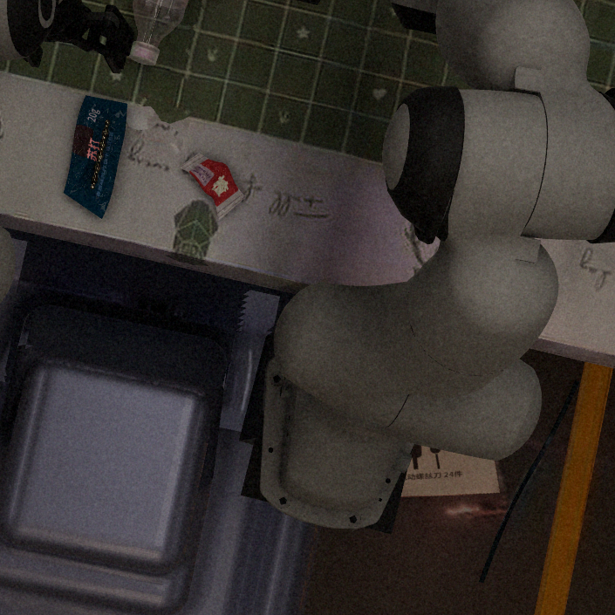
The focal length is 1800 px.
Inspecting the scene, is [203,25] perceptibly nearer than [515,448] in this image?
No

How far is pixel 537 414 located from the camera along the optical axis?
1.654m

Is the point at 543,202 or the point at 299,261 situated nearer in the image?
the point at 543,202

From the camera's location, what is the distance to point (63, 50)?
6.558 ft

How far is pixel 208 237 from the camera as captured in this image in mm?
2002

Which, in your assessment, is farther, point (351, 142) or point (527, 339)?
point (351, 142)

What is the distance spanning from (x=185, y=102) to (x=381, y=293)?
1.709 ft

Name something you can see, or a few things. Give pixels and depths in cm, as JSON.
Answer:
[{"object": "blue snack packet", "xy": [78, 184], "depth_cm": 197.5}, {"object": "red packaged snack", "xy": [207, 177], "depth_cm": 199.7}]

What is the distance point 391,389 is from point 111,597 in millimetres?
581

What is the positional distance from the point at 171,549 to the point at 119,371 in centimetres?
20.0

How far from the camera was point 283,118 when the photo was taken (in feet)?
6.651

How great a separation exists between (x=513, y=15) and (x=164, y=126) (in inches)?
27.49

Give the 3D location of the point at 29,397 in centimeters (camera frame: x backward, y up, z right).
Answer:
(-193.6, -9.7, -29.9)

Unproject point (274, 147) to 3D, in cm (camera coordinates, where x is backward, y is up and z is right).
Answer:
(-202.3, 17.9, -3.7)

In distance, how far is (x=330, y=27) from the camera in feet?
6.709

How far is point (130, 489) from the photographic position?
1.934 metres

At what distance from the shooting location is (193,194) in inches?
78.91

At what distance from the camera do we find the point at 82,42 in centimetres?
178.4
